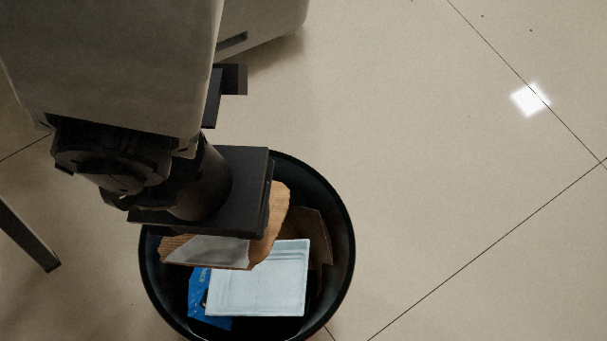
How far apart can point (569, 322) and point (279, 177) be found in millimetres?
563

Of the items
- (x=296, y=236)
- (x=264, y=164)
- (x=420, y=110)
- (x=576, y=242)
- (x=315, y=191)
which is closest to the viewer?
(x=264, y=164)

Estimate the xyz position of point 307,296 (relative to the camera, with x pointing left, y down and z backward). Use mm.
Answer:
(-7, 197, -1027)

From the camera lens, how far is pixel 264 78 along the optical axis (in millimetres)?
1220

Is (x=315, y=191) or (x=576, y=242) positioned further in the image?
(x=576, y=242)

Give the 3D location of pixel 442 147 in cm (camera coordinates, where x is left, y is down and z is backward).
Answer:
(-25.4, -4.2, -119.6)

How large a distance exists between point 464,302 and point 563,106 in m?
0.447

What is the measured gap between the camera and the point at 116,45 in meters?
0.266

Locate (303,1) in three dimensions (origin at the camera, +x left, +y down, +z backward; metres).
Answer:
(0.001, -0.291, -1.126)

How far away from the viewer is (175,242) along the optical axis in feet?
1.935

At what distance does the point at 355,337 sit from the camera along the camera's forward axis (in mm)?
1045

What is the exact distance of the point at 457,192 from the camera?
1.162 meters

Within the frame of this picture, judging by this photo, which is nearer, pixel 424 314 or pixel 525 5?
pixel 424 314

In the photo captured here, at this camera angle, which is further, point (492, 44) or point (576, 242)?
point (492, 44)

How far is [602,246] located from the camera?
1.146 m

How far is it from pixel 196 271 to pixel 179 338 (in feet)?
0.447

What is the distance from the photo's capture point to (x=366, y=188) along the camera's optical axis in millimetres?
1150

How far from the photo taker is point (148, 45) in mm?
264

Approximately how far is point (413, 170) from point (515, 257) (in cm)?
23.0

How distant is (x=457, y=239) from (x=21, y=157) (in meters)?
0.759

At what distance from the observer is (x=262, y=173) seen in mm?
484

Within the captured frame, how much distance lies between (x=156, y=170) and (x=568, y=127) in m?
1.055

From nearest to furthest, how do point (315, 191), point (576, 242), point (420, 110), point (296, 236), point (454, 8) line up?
1. point (315, 191)
2. point (296, 236)
3. point (576, 242)
4. point (420, 110)
5. point (454, 8)
